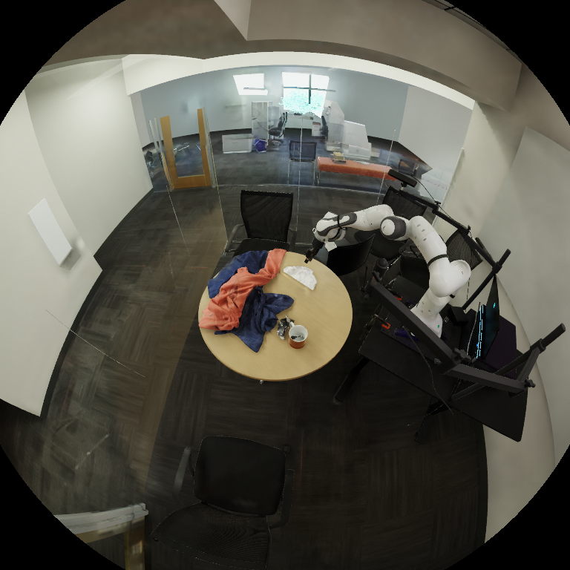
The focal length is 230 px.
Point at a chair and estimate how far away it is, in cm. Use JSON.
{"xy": [259, 212], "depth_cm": 188.8}
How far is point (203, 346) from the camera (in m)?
1.858
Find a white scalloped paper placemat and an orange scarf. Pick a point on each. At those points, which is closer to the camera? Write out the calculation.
White scalloped paper placemat: at (302, 275), depth: about 143.2 cm
Orange scarf: at (237, 293), depth: about 122.5 cm
Compare the depths: 122.5 < 143.2
Closer to the camera: orange scarf
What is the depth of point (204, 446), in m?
0.941
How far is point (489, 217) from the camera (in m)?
1.342
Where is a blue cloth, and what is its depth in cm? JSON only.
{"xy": [258, 325], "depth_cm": 117.1}
